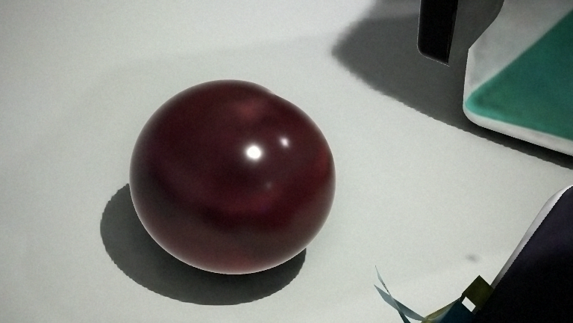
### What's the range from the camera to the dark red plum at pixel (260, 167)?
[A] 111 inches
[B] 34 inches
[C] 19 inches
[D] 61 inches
C

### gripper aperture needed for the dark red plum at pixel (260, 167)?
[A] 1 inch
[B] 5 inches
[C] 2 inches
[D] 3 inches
C

